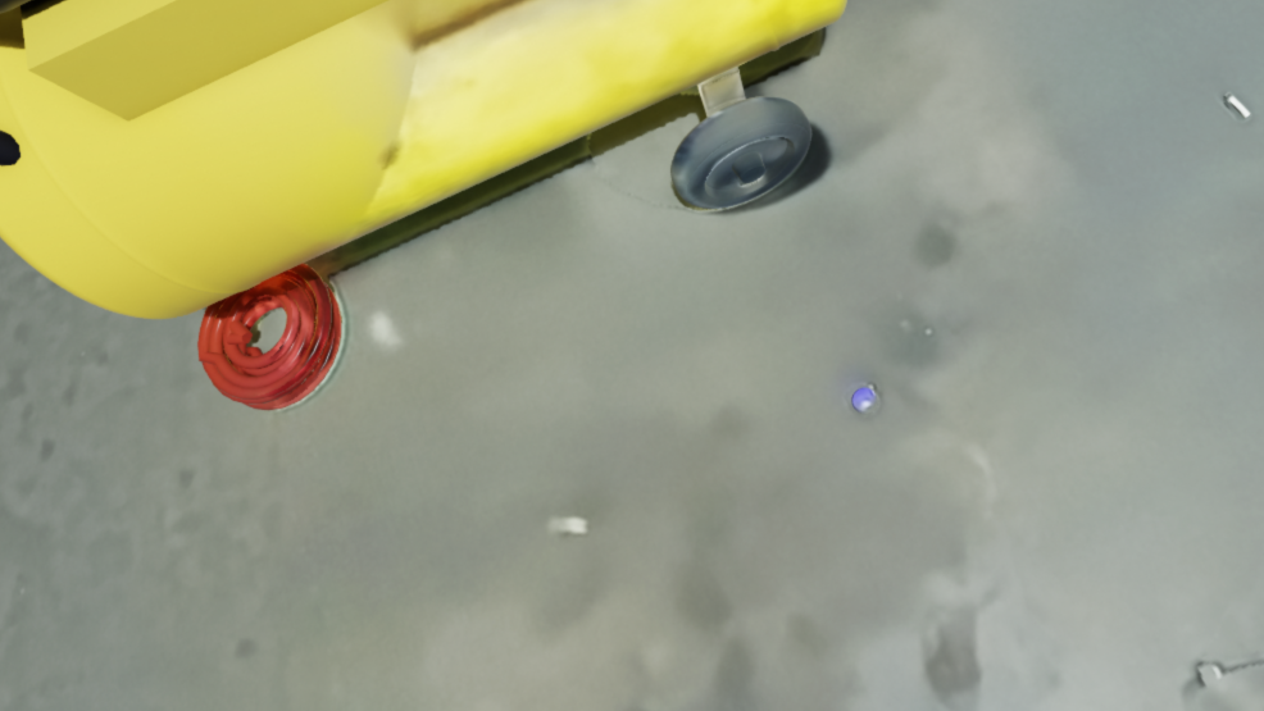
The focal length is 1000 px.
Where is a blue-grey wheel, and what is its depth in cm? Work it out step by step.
Location: (742, 136)
Edges: (674, 185), (807, 118)
Apparent size = √((807 − 674)² + (185 − 118)²) = 149 px
Physical size ≈ 11.0 cm
Depth = focal length × physical size / apparent size = 1000 × 11.0 / 149 = 73.8 cm
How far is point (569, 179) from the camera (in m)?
0.850
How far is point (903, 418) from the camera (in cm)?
72.7
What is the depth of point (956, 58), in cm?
80.5
